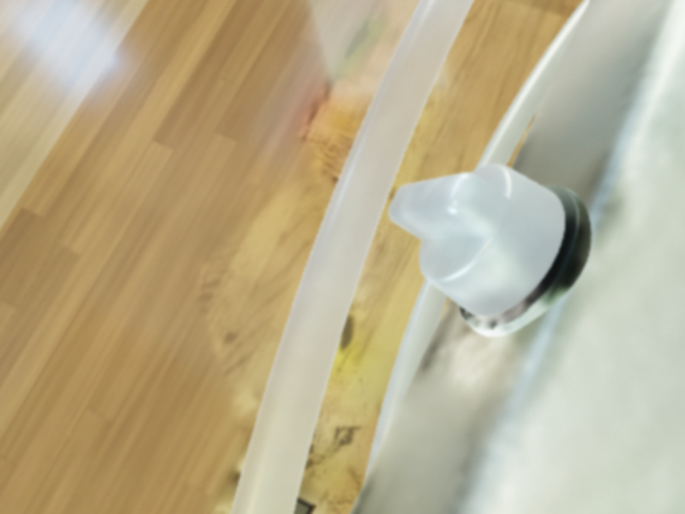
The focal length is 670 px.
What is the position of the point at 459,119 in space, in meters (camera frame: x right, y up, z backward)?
(0.215, 0.253, -1.211)

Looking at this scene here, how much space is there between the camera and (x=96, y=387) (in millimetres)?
1182

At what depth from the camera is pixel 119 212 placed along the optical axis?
50.46 inches

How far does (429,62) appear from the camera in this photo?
311 millimetres

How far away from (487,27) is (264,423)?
1.155 meters

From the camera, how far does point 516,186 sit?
0.578 feet

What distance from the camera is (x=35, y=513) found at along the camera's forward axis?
3.723ft

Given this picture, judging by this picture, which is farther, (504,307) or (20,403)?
(20,403)

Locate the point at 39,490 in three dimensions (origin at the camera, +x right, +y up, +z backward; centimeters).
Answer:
(-51.0, -39.5, -114.5)

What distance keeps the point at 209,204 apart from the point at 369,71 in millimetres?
398

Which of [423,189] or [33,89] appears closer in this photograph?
[423,189]

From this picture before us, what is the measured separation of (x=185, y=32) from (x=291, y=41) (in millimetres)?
233

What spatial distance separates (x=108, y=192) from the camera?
129.9 centimetres

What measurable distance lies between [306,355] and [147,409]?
3.159 feet

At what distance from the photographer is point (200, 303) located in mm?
1195

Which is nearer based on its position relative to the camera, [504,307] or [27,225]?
[504,307]

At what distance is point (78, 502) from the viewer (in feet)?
3.696
